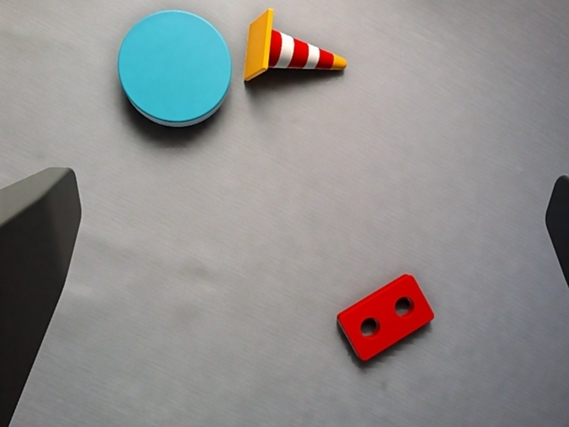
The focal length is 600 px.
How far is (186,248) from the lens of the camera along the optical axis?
0.286 metres

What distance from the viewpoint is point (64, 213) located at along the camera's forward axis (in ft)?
0.329

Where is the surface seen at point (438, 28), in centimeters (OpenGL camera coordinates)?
(7.9, 9.4, -30.5)

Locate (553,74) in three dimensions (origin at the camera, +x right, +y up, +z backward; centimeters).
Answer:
(14.1, 7.3, -31.4)

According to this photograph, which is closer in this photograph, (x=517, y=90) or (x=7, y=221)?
(x=7, y=221)

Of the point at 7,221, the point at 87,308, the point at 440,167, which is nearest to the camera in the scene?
the point at 7,221

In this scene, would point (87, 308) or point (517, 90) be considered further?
point (517, 90)

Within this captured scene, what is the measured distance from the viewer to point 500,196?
309 mm

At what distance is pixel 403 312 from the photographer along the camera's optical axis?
0.988ft

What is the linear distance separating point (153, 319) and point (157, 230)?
42 mm

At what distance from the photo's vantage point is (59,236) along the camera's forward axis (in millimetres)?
98

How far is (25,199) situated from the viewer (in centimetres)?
8.8

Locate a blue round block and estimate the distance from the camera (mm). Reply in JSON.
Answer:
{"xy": [172, 91], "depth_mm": 272}

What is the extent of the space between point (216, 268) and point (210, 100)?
80mm

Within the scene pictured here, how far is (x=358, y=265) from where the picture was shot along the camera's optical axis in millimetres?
298

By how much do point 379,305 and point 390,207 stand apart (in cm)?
4.9

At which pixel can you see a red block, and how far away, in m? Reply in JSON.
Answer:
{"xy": [393, 326], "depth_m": 0.293}

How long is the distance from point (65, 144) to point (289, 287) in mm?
126

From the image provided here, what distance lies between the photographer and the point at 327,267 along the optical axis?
11.65 inches
